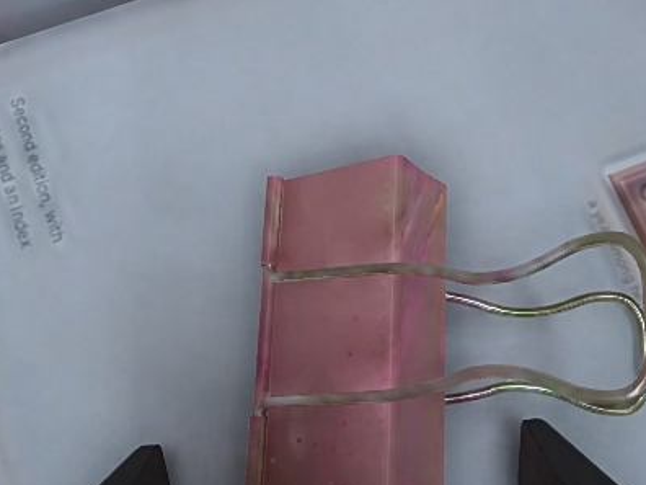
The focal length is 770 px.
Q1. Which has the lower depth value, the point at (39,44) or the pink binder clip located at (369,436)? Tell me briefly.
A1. Should be the pink binder clip located at (369,436).

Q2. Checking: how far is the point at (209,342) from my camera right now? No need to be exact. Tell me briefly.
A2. 0.13 metres from the camera.

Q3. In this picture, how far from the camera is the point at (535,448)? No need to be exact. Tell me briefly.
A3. Looks like 0.10 metres.

